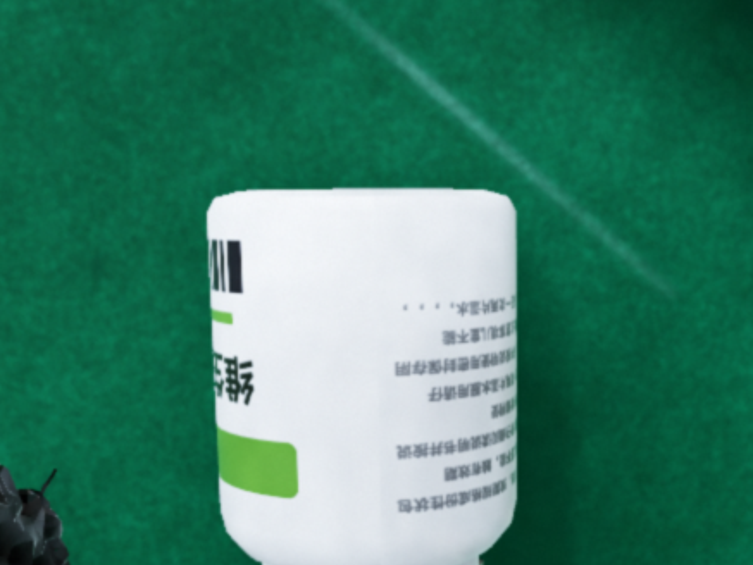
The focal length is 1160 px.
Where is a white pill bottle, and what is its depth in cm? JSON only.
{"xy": [336, 350], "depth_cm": 11.3}
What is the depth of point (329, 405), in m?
0.11
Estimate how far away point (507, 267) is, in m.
0.12
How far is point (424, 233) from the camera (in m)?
0.11
